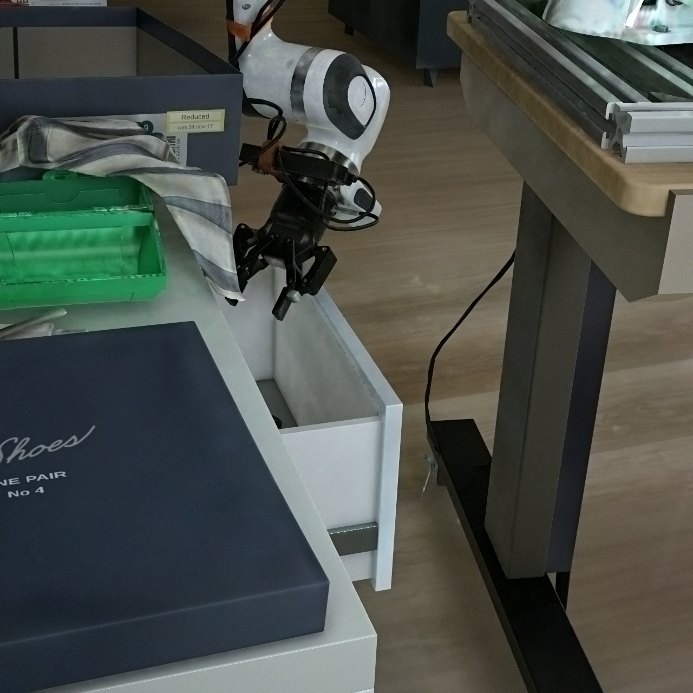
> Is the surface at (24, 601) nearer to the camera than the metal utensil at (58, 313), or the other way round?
surface at (24, 601)
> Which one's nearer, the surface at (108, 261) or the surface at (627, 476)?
surface at (108, 261)
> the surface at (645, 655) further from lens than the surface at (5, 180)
Yes
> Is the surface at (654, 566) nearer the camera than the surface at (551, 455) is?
No
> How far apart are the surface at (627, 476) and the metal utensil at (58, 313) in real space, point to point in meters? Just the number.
1.172
